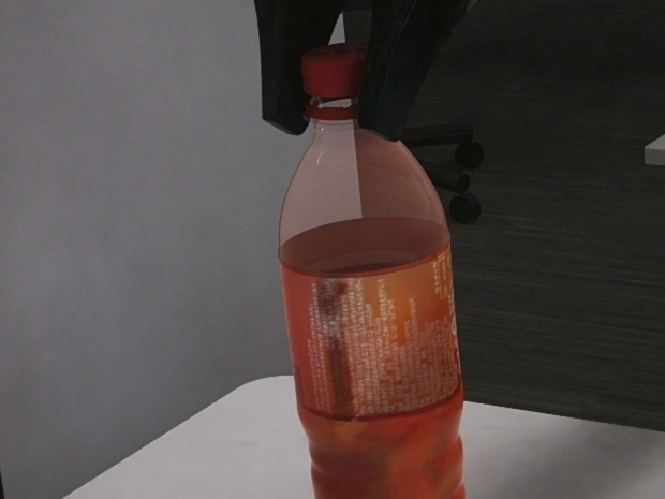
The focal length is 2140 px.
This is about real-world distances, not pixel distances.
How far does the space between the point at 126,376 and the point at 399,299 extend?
0.470 m

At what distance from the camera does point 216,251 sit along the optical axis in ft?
4.151

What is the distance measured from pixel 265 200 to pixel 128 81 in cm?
16.5

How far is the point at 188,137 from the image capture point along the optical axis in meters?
1.232

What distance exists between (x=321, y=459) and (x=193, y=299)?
47.6 centimetres

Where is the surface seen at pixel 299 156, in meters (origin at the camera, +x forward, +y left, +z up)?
(1.345, 0.021, 0.059)

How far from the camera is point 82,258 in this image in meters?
1.150

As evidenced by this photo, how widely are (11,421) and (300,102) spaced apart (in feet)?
1.345

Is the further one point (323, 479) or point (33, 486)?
point (33, 486)

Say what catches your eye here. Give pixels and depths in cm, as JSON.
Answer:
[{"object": "orange soda bottle", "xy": [392, 339], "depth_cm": 75.0}]

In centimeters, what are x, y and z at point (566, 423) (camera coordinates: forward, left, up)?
(113.9, -12.5, -9.3)

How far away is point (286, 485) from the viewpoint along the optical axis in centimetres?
109.0

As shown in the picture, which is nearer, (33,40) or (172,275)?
(33,40)

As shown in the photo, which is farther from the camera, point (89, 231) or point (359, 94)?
point (89, 231)

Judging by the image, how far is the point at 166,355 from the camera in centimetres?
122.6

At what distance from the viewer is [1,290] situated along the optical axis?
3.584 ft

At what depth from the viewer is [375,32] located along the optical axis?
2.380 feet

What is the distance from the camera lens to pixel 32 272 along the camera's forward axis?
1113 millimetres
